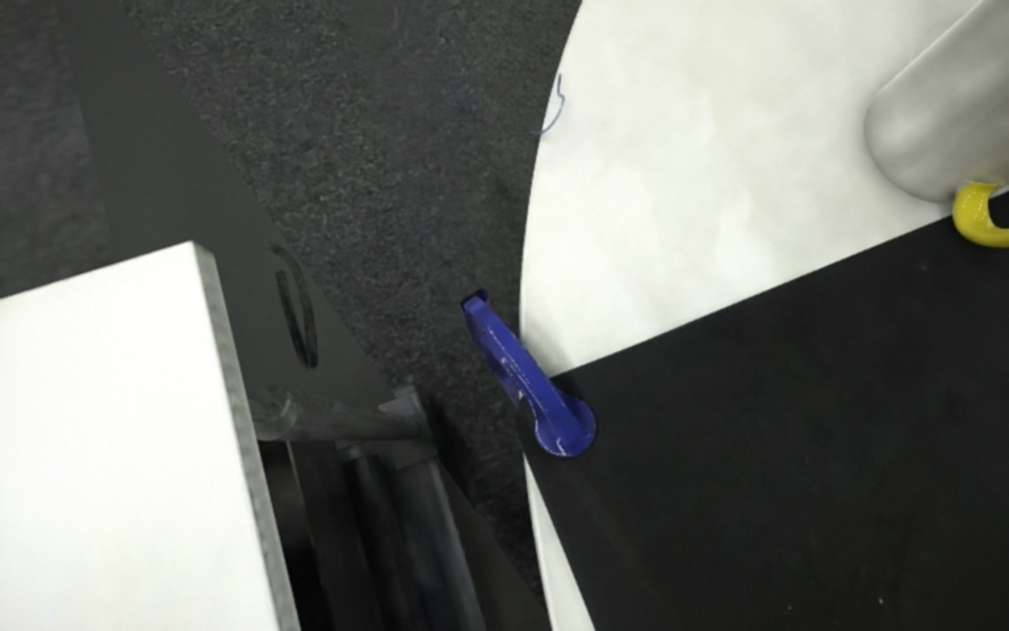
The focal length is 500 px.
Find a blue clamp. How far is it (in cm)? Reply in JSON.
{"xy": [574, 425], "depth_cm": 22.9}
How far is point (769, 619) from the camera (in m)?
0.225
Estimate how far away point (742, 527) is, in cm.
23.4
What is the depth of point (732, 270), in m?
0.265
